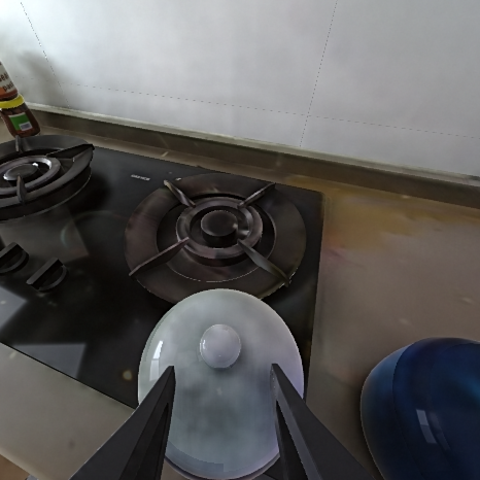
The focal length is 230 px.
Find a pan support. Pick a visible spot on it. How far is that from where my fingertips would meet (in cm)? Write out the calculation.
Where the fingertips would meet: at (222, 373), depth ≈ 11.8 cm
Pan support: at (286, 232), depth ≈ 32.1 cm
Forward = object depth − fingertip depth = 32.1 − 11.8 = 20.3 cm
Right of the fingertips ≈ 8.8 cm
Down from the fingertips ≈ -7.3 cm
Distance = √(forward² + right² + down²) = √(20.3² + 8.8² + (-7.3)²) = 23.3 cm
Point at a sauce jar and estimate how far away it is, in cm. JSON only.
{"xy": [1, 96], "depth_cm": 53.5}
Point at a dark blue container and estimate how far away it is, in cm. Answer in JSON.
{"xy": [378, 409], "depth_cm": 18.2}
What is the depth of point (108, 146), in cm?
58.1
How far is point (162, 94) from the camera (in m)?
0.494
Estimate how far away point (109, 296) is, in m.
0.297
